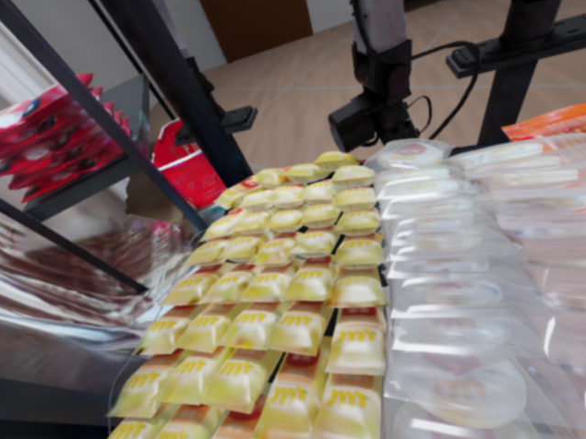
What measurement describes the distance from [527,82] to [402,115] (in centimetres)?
25.5

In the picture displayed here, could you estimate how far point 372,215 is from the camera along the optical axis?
0.235 m

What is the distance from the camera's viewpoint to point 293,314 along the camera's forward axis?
20.2cm

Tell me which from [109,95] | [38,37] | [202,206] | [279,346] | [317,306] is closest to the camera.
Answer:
[279,346]

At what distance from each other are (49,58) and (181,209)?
0.448 meters

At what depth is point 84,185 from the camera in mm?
674

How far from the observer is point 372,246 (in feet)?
0.694

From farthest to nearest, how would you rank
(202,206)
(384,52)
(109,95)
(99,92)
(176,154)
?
(109,95) → (176,154) → (202,206) → (99,92) → (384,52)

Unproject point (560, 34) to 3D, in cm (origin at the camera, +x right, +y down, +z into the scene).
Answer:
(42.4, -29.3, 39.6)

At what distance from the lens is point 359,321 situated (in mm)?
188

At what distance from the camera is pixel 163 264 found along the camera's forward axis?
102.8cm

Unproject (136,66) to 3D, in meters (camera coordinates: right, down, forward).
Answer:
(-0.931, -0.907, 1.491)

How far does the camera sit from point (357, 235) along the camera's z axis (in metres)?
0.244

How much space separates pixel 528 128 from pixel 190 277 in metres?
0.447

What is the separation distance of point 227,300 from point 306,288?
7.1 cm

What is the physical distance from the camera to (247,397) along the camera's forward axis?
0.550 feet

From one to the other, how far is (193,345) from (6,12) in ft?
2.268

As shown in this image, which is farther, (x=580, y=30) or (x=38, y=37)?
(x=38, y=37)

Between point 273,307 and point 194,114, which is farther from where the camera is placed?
point 194,114

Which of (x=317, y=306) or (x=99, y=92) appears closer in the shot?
(x=317, y=306)

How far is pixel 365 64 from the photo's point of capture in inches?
14.82

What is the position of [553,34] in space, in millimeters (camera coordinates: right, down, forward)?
(419, -298, 402)
